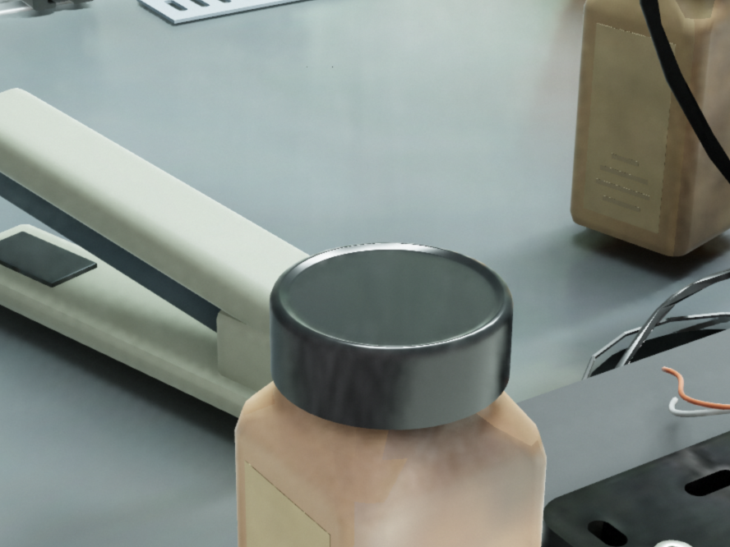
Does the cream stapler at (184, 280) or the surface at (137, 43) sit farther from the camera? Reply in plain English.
Given the cream stapler at (184, 280) and the surface at (137, 43), the farther one from the lens is the surface at (137, 43).

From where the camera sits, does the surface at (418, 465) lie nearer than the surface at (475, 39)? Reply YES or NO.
YES

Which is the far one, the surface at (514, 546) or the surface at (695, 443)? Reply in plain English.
Measured from the camera, the farther of the surface at (514, 546) and the surface at (695, 443) is the surface at (695, 443).

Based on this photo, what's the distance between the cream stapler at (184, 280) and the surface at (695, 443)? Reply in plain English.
From the cream stapler at (184, 280) to the surface at (695, 443) it is 0.140 m.

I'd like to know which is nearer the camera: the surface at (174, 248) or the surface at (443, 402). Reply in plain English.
Of the surface at (443, 402) and the surface at (174, 248), the one nearer the lens is the surface at (443, 402).

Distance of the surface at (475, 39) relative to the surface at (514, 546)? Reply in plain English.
Between the surface at (514, 546) and the surface at (475, 39), the distance is 0.464 m.

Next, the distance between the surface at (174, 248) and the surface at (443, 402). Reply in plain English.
In the real scene, the surface at (174, 248) and the surface at (443, 402) are separated by 0.181 m, point to point.

